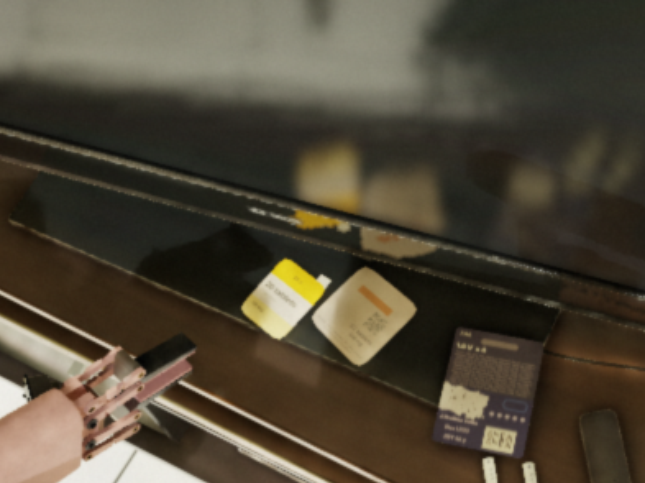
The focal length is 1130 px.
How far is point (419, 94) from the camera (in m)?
0.811
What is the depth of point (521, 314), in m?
1.114
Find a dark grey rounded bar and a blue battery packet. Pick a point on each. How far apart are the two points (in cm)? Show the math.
Dark grey rounded bar: at (606, 446), depth ≈ 104.4 cm
Blue battery packet: at (501, 393), depth ≈ 106.6 cm
Gap across the image ≈ 10.6 cm
Depth gap = 106.6 − 104.4 = 2.2 cm
Straight-line distance = √(gap across the image² + depth gap²) = √(10.6² + 2.2²) = 10.8 cm
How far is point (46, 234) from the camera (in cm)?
117.7
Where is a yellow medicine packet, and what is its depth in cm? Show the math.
Position in the image: (284, 303)
Opposite edges: (259, 325), (306, 272)
Size in pixels = √((306 − 259)² + (325 − 272)²) = 71 px
Actual size ≈ 7.0 cm
Depth = focal length × actual size ÷ size in pixels = 1130 × 7.0 ÷ 71 = 111.4 cm
